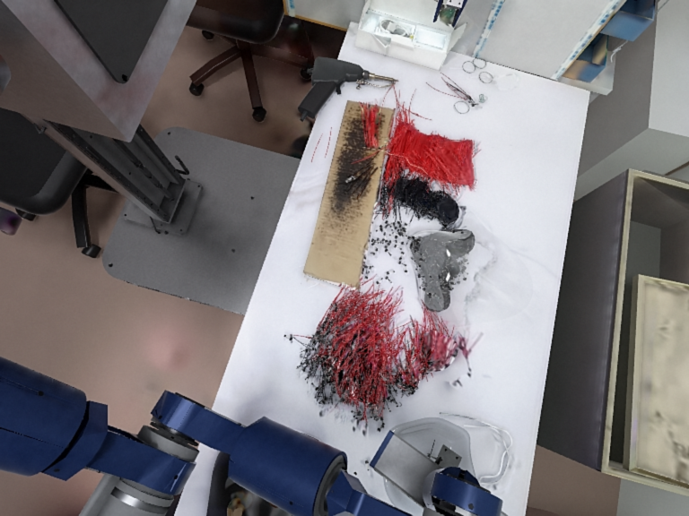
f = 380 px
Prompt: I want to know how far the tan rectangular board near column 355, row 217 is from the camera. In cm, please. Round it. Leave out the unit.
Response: 79

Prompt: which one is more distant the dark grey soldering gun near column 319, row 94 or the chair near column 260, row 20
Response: chair

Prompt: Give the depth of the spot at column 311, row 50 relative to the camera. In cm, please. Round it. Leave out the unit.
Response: 176

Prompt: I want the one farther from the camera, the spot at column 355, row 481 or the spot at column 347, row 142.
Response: spot at column 347, row 142

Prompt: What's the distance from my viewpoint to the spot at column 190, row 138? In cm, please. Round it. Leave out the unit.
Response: 123

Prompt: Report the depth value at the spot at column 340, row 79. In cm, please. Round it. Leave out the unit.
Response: 85

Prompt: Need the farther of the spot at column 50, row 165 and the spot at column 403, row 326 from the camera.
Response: spot at column 50, row 165

